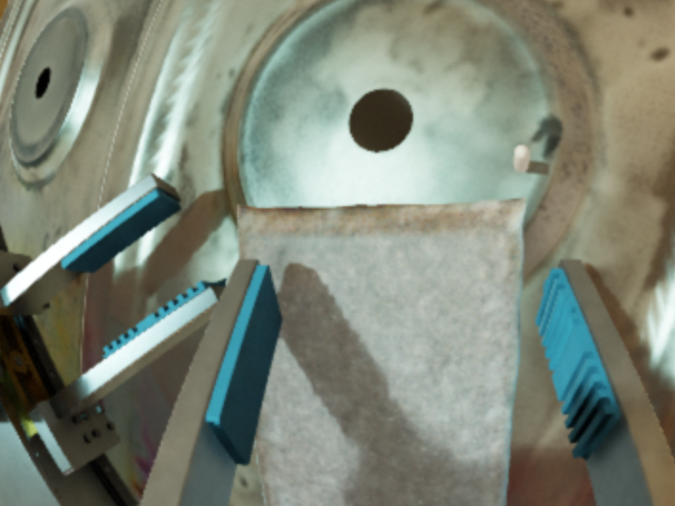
- Distance of the point at (35,459) from the lens?
(1) 11.6 cm
(2) 19.0 cm
- (1)
- Distance of the point at (161,214) from the lens?
(1) 56.5 cm
(2) 14.8 cm
(3) 28.9 cm
- (2)
- Distance of the point at (584,447) from the lens?
(1) 17.9 cm
(2) 11.6 cm
(3) 4.8 cm
(4) 7.5 cm
- (4)
